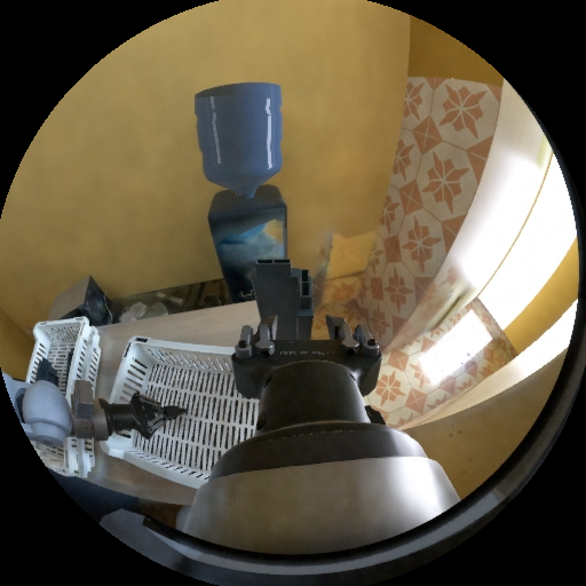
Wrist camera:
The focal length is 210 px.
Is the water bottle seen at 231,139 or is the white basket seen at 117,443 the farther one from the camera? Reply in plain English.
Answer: The more distant is the water bottle.
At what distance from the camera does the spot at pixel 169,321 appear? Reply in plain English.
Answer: Approximately 52.8 centimetres.
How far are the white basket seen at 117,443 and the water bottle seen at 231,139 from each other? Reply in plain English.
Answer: About 77.6 centimetres apart.
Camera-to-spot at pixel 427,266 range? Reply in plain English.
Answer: Approximately 76.4 centimetres.
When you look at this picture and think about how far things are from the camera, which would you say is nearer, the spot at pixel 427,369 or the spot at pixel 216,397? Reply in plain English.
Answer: The spot at pixel 216,397 is nearer the lens.
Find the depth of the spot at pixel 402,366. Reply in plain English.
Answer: It's roughly 117.8 centimetres from the lens.
